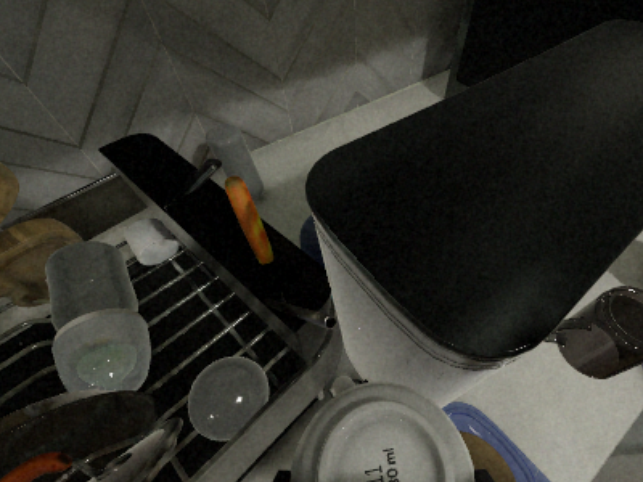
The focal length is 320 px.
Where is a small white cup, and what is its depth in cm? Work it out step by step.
Pixel: (155, 235)
Opposite edges: (138, 220), (163, 260)
Apparent span = sqrt((163 - 138)**2 + (260 - 220)**2) = 47 px
Real span ~ 5.3 cm
Depth = focal length * real span / apparent span = 320 * 5.3 / 47 = 36.1 cm
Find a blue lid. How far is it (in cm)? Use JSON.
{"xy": [492, 434], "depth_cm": 31.6}
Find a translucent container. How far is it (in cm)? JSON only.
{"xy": [86, 314], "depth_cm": 26.6}
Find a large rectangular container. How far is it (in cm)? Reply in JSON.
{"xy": [534, 219], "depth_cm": 15.1}
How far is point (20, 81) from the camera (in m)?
0.347
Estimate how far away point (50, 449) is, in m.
0.237
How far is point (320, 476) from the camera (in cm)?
12.7
